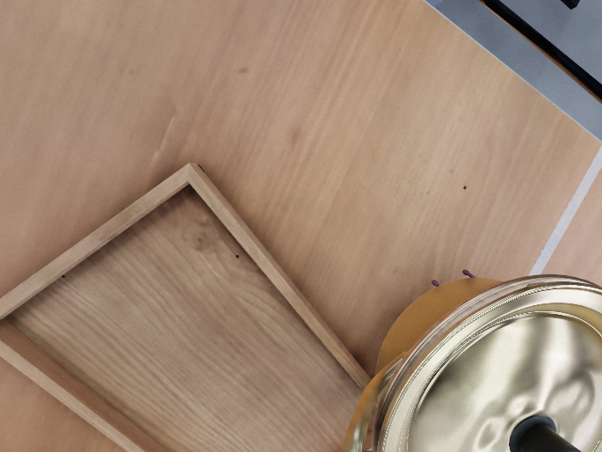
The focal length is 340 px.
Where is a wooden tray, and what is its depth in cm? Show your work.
Position in the image: (197, 311)
Edges: (99, 430), (289, 277)
Apparent size = √((289 − 99)² + (430 − 277)²) = 244 px
Real size ≈ 16.1 cm
Distance from the camera = focal length × real size ÷ apparent size = 340 × 16.1 ÷ 244 = 22.4 cm
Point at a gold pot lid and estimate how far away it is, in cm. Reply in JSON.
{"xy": [539, 423], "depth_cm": 17.5}
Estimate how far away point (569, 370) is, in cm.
17.7
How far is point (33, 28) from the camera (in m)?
0.187
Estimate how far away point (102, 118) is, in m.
0.205
